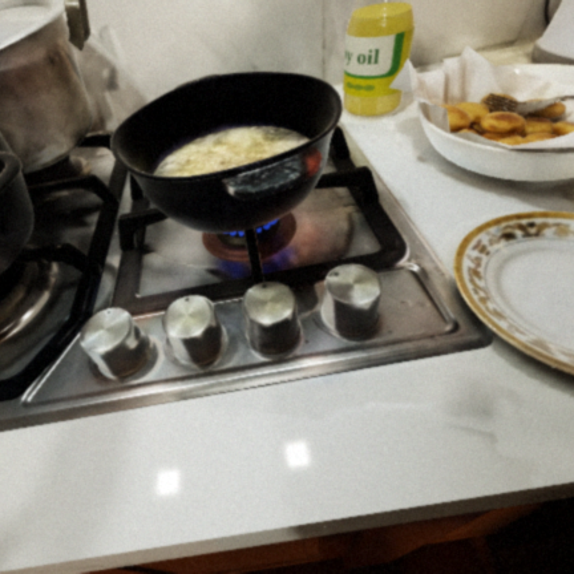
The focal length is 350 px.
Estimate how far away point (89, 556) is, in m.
0.188
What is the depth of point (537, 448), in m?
0.190
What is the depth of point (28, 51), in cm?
35.1
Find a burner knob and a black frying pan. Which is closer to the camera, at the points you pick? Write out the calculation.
Burner knob: pixel (128, 342), depth ≈ 24.0 cm
Black frying pan: pixel (282, 124), depth ≈ 34.0 cm
Compare the depths: 24.0 < 34.0
Answer: burner knob
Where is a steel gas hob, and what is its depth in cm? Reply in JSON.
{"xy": [437, 322], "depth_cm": 24.8}
